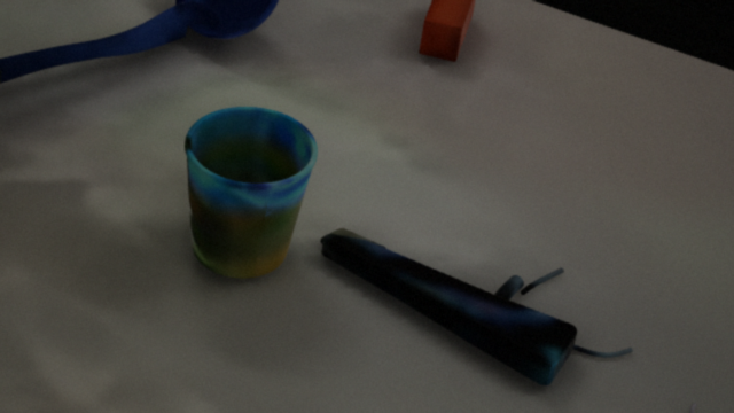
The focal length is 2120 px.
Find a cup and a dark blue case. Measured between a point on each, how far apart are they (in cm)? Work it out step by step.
Cup: pixel (262, 202), depth ≈ 115.0 cm
Dark blue case: pixel (468, 316), depth ≈ 116.6 cm
Difference in the image plane ≈ 12.9 cm
Depth difference = 116.6 - 115.0 = 1.6 cm
Straight-line distance = √(difference in the image plane² + depth difference²) = √(12.9² + 1.6²) = 13.0 cm
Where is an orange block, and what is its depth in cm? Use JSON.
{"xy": [438, 29], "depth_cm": 138.0}
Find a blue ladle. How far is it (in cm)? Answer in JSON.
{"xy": [246, 13], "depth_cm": 137.5}
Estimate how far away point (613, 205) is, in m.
1.291
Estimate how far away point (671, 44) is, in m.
2.849
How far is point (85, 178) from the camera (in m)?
1.250
